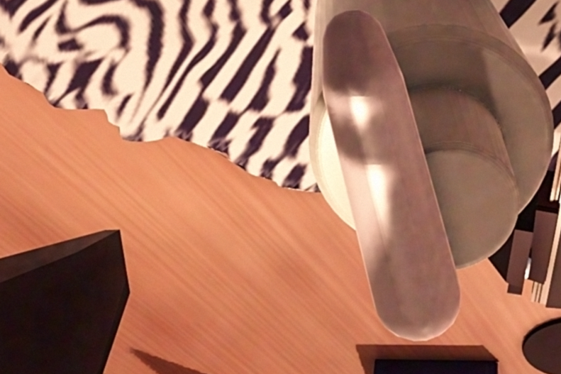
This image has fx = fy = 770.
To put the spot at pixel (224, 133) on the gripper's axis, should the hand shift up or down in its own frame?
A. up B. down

B

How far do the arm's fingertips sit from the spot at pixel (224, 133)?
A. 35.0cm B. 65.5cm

A

